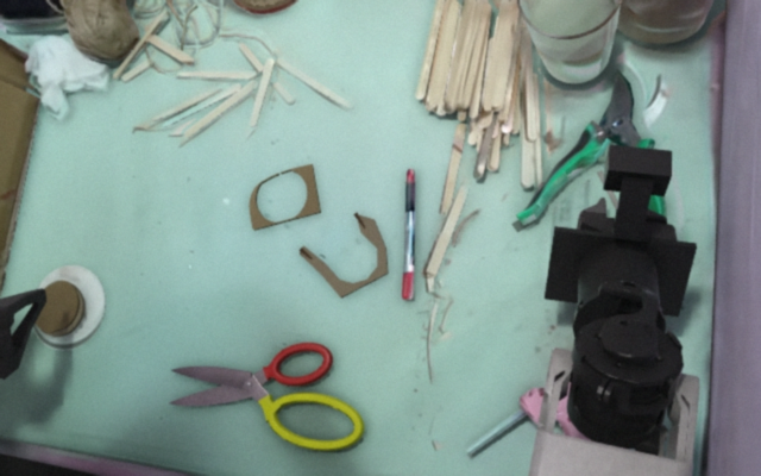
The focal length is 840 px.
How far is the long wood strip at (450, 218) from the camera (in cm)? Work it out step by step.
Actual size ≈ 9.1 cm
Edges: (427, 278), (464, 185)
Size in the image = √((464 - 427)² + (278 - 185)²) = 100 px
Depth = focal length · actual size / size in the image = 840 · 9.1 / 100 = 76.4 cm
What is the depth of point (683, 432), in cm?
50.5
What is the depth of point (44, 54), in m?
0.921
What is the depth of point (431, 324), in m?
0.742
